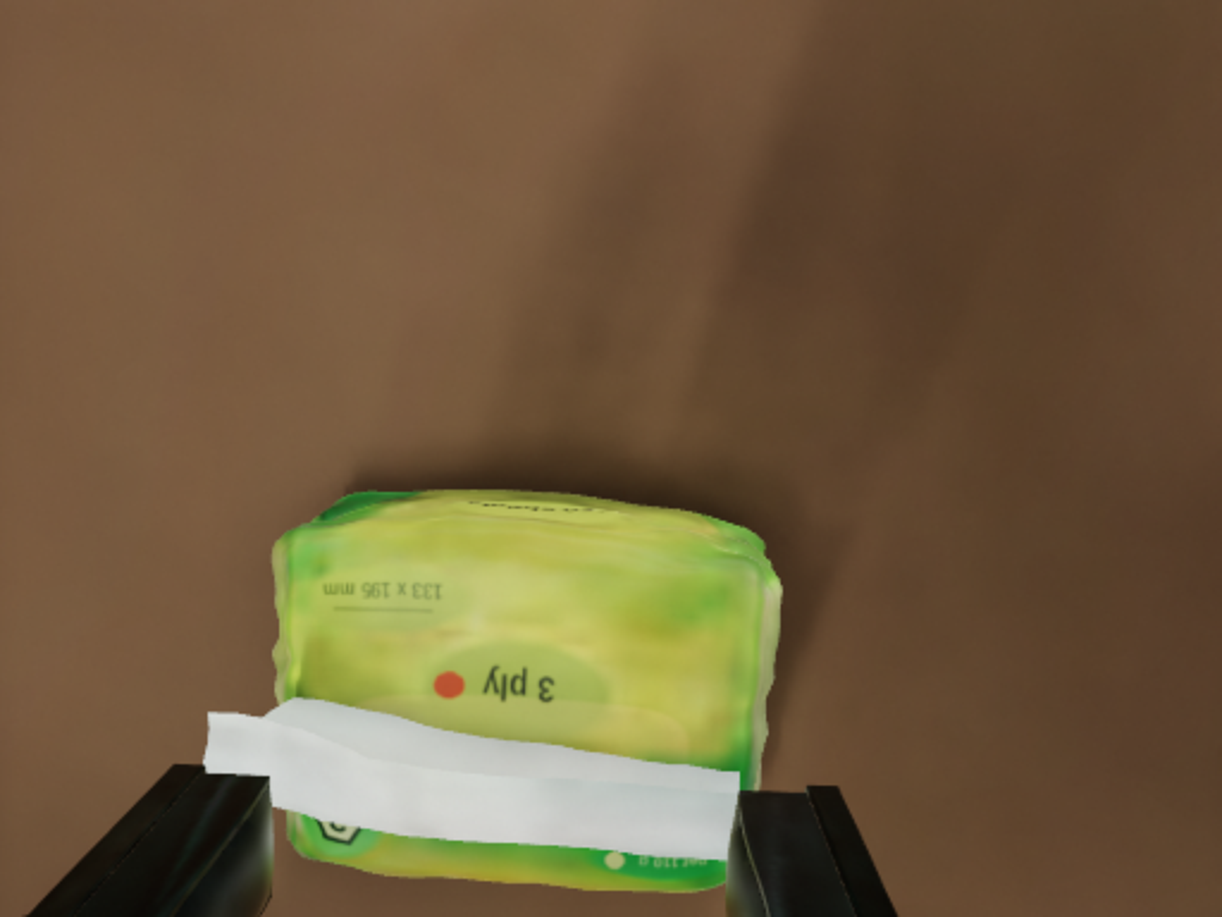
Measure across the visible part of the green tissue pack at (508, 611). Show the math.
True span ≈ 13.6 cm
Opposite edges: (272, 567), (773, 661)
Apparent span = √((773 − 272)² + (661 − 567)²) = 510 px
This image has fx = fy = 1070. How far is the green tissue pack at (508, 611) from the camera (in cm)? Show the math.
Depth = focal length × true span / apparent span = 1070 × 13.6 / 510 = 28.5 cm
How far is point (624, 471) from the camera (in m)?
0.326
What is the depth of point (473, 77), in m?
0.307
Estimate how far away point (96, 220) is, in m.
0.319
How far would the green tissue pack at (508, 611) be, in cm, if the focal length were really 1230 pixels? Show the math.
Depth = focal length × true span / apparent span = 1230 × 13.6 / 510 = 32.8 cm
